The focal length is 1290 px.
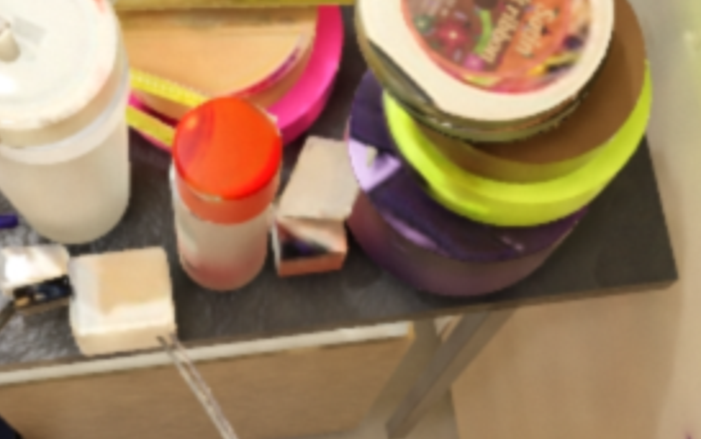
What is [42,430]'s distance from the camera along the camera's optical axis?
1.368 metres

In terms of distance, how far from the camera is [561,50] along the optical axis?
2.133ft

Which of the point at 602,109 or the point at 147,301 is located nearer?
the point at 602,109

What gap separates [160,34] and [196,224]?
0.155m

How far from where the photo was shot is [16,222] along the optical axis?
81.6cm

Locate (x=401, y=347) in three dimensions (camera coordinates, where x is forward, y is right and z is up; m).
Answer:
(1.203, 0.048, -0.120)

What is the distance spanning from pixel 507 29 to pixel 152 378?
63.8 cm

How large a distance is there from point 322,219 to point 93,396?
51.4 centimetres

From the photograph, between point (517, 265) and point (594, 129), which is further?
point (517, 265)

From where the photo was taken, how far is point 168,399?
4.245ft

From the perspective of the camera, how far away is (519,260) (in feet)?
2.528

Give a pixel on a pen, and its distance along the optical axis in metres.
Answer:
[6, 224], 0.815 metres

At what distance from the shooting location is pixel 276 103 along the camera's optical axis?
82.7 cm

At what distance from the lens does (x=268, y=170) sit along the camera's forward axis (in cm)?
64.8

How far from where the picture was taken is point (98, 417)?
1340mm

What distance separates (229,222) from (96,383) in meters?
0.537

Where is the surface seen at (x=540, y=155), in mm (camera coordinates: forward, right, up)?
(696, 103, 35)

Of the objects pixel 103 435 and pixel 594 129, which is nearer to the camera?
pixel 594 129
